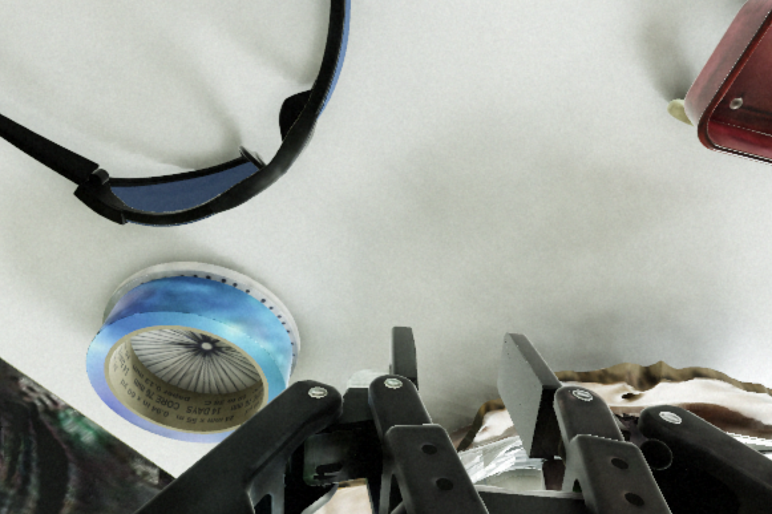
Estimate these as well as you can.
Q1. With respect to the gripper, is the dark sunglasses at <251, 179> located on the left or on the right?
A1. Left.

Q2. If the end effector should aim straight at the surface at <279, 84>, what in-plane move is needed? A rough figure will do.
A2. 7 centimetres to the left, 9 centimetres up.

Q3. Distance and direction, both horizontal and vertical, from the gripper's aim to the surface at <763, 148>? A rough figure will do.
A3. 10 centimetres to the right, 7 centimetres up.

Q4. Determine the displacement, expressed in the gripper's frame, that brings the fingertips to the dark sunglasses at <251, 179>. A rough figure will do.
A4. 7 centimetres to the left, 6 centimetres up, 2 centimetres forward.

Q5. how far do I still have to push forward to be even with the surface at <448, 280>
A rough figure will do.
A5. 8 centimetres.

